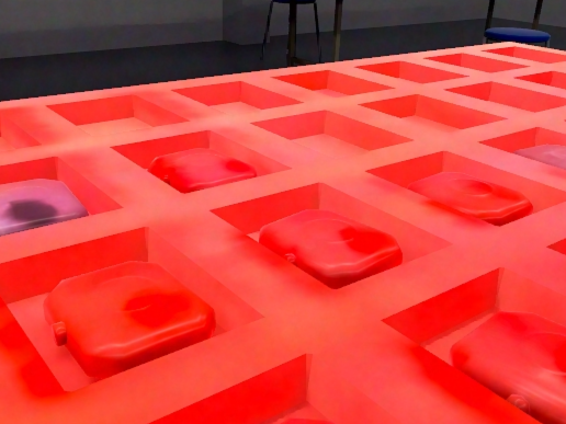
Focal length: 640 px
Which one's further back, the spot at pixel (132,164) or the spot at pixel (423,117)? It would be the spot at pixel (423,117).
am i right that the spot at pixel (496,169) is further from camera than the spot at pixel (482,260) yep
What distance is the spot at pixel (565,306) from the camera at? It's roughly 16.5 cm from the lens.
